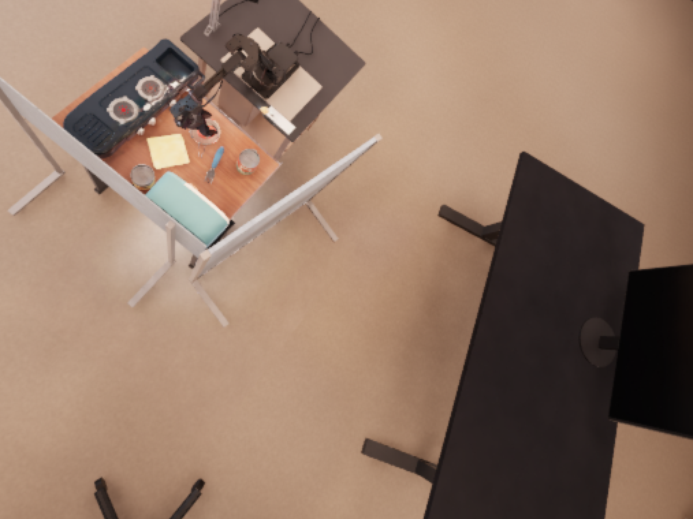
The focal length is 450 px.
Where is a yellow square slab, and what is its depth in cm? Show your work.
Position in the image: (160, 150)
Opposite edges: (150, 154), (185, 147)
Size in the image = sqrt((185 - 150)^2 + (154 - 147)^2) = 36 px
Actual size ≈ 10.8 cm
Depth = focal length * actual size / size in the image = 450 * 10.8 / 36 = 135.0 cm
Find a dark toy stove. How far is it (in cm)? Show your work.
Position in the image: (131, 94)
Opposite edges: (114, 77), (154, 124)
Size in the image = sqrt((154 - 114)^2 + (124 - 77)^2) = 62 px
Actual size ≈ 18.4 cm
Depth = focal length * actual size / size in the image = 450 * 18.4 / 62 = 133.5 cm
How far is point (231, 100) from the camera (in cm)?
200.2
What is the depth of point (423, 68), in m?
2.833
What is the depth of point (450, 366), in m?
2.432
